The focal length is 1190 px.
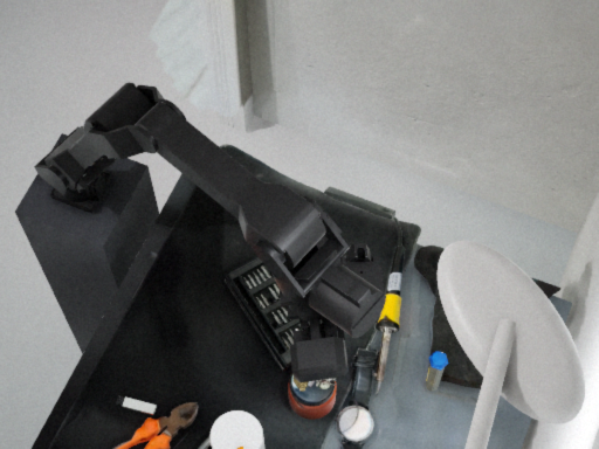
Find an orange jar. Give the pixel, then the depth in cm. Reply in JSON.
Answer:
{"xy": [296, 408], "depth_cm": 151.7}

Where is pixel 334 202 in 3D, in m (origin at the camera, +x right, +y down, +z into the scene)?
(0.049, -0.031, 1.692)

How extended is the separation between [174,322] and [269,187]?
0.42 meters

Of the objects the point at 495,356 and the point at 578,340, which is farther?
the point at 578,340

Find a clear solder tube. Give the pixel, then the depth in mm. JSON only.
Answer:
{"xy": [434, 384], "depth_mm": 1529}

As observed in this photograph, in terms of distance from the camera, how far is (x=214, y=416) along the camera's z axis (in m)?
1.54

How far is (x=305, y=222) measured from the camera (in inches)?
48.02

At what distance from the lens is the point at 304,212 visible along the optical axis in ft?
4.01

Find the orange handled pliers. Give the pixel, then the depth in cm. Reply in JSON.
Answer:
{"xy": [178, 415], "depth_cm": 152.8}

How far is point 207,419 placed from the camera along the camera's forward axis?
5.050 feet

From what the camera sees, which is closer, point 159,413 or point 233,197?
point 233,197

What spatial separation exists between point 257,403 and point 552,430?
0.45m

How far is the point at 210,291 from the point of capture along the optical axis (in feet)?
5.32

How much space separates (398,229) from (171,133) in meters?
0.49

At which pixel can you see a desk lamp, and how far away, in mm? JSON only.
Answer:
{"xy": [500, 309], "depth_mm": 869}

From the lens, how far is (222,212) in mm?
1675

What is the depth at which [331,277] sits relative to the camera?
1244 millimetres

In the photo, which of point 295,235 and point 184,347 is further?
point 184,347

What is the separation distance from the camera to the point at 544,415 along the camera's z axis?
0.83 metres

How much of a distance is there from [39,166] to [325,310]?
1.771 ft

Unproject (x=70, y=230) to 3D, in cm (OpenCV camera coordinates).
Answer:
(-32.0, 0.9, 166.8)
